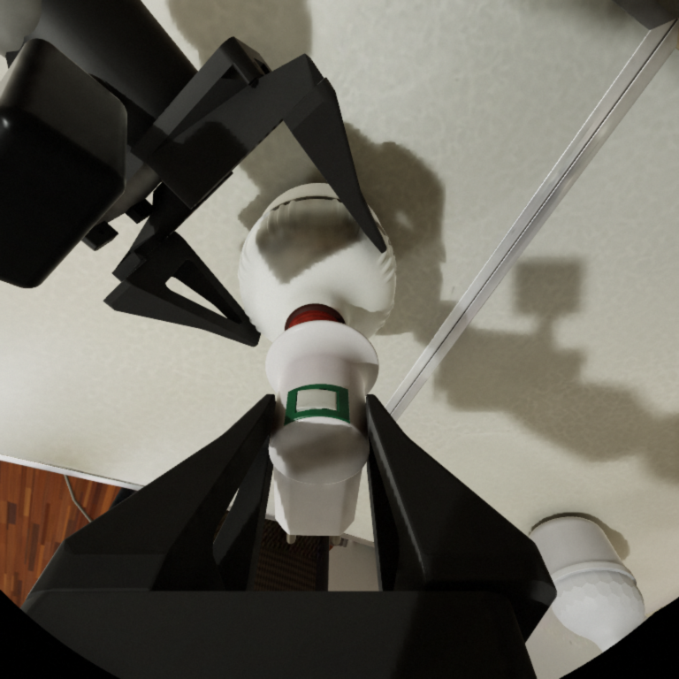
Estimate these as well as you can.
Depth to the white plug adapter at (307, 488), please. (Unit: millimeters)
125 millimeters, roughly.

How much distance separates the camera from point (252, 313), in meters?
0.209 meters or so.

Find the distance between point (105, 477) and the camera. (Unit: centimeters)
44.6 centimeters.

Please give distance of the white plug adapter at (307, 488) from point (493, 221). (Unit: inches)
Estimated: 10.1 inches.

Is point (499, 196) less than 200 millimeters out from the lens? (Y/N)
N

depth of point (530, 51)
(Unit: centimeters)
The camera is 23.1 centimeters from point (530, 51).

